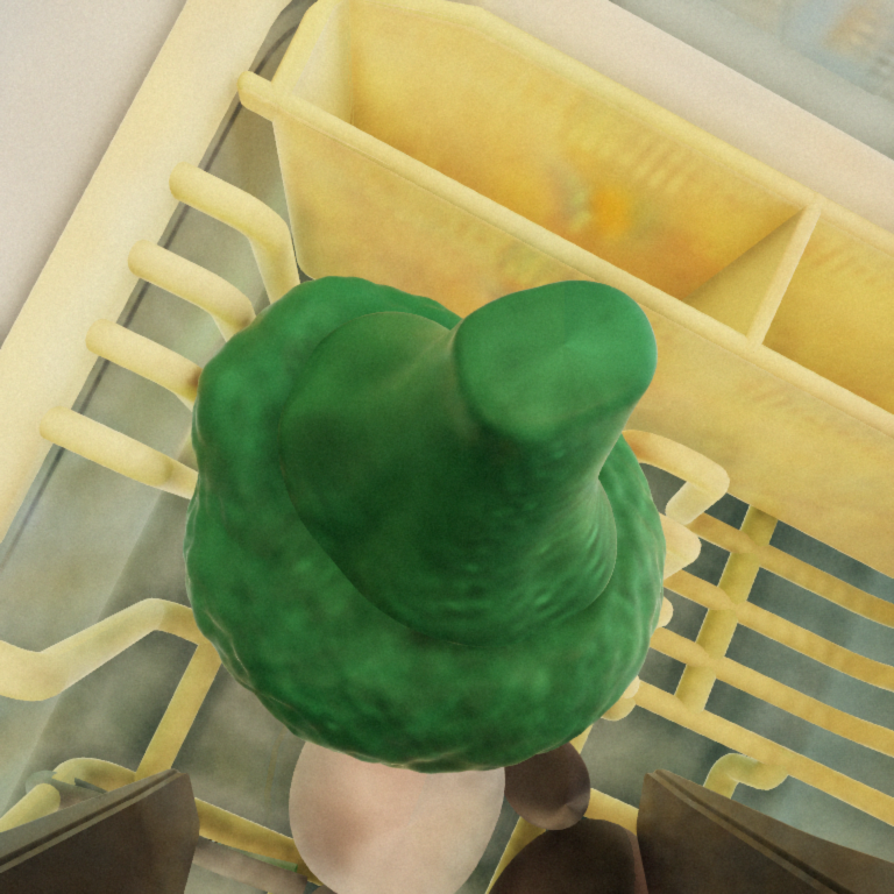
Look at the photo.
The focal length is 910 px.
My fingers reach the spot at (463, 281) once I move 0.6 centimetres to the right, 6.2 centimetres up and 2.2 centimetres forward.
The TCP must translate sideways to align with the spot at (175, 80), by 2.1 centimetres to the left.
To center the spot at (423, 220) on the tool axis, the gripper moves 0.1 centimetres to the right and 7.1 centimetres up.
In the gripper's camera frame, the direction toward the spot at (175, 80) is up.
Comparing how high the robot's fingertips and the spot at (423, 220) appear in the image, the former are lower.
